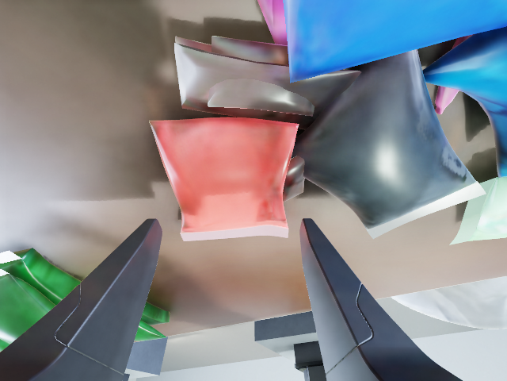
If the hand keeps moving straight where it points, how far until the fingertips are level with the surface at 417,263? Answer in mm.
19 millimeters

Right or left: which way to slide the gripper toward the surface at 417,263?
right

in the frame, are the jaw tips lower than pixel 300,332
no

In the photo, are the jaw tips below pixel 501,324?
no

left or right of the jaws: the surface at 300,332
right

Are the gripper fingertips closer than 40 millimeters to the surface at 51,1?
no

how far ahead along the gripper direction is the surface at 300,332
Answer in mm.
27 millimeters

